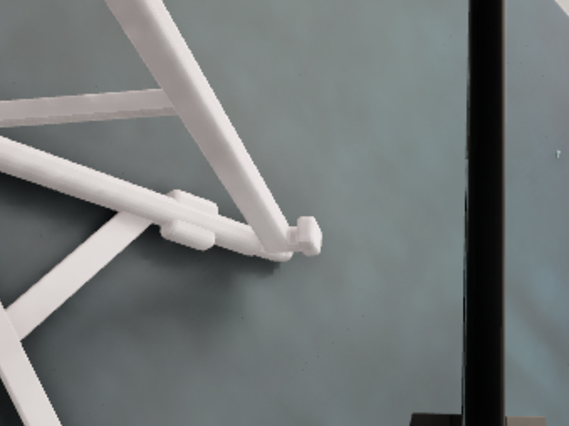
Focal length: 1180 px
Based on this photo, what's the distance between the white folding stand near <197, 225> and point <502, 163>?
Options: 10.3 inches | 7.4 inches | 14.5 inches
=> 14.5 inches
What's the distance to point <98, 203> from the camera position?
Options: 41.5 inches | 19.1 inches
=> 19.1 inches
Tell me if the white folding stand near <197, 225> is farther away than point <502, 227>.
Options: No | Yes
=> Yes
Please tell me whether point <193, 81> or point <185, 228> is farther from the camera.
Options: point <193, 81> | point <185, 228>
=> point <185, 228>
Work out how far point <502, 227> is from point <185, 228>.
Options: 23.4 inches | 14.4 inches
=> 14.4 inches
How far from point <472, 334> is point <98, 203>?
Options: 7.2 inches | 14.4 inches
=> 14.4 inches
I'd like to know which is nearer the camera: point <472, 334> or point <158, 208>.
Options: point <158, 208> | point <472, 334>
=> point <472, 334>
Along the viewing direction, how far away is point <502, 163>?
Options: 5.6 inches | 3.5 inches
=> 5.6 inches
